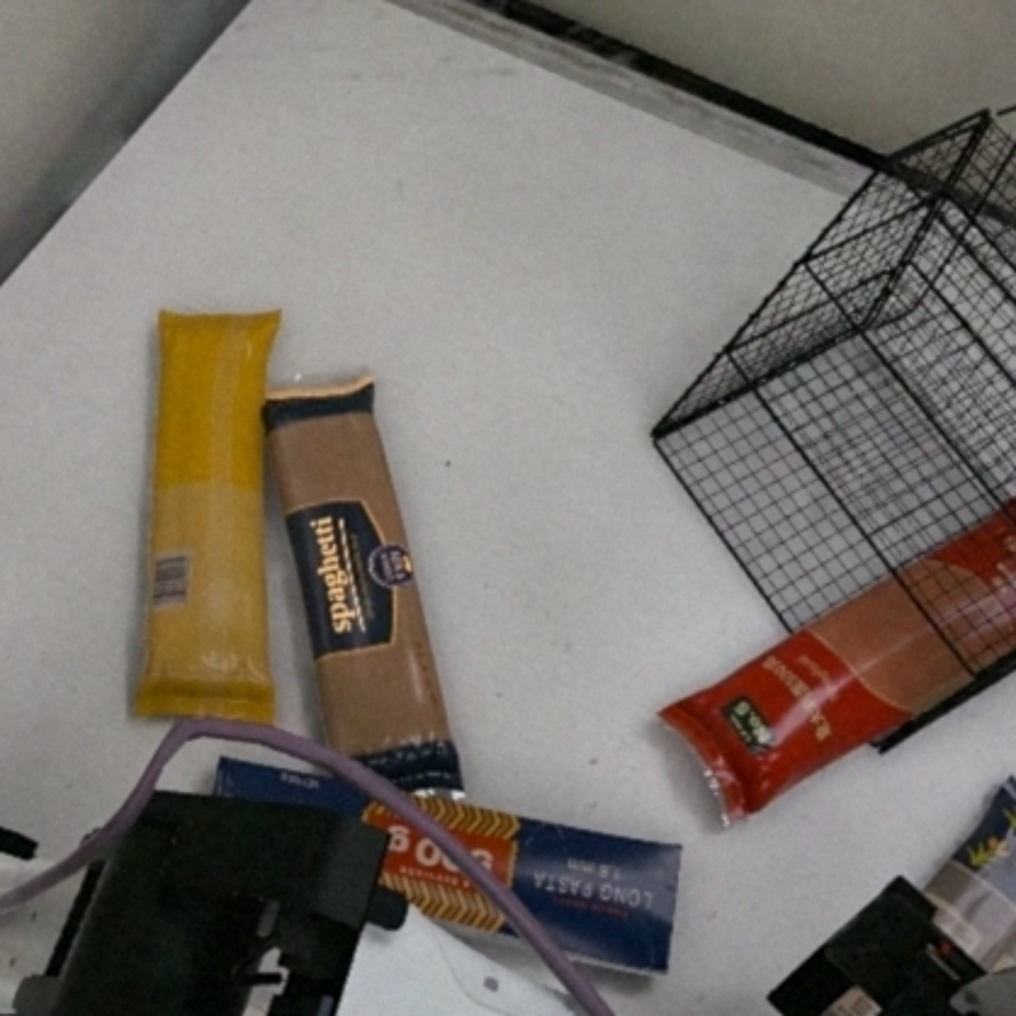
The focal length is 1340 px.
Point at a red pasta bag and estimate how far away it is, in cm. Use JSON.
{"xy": [895, 662], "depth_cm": 82.4}
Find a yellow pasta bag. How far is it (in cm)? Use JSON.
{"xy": [200, 421], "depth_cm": 89.1}
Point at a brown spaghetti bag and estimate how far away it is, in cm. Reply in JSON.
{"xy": [348, 577], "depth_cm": 84.4}
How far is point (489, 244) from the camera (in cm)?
101.0
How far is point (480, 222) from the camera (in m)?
1.020
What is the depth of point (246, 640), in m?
0.828
